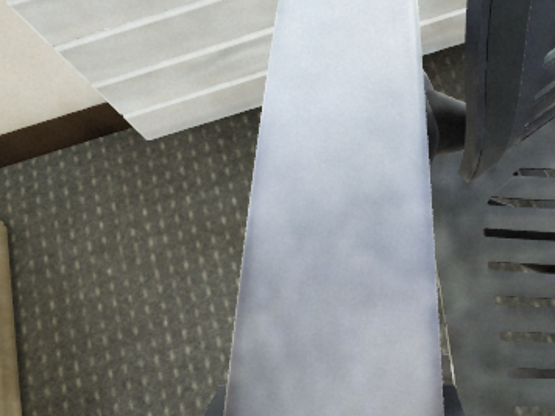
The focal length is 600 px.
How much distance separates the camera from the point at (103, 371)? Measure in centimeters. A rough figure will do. That's 95 cm.
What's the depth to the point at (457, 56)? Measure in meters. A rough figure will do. I'd estimate 0.99 m.
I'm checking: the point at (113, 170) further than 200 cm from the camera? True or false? False
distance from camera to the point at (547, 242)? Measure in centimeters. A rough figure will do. It's roughly 42 cm from the lens.
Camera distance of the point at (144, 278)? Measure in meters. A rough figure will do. Looks like 0.99 m.
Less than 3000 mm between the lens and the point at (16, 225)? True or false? True
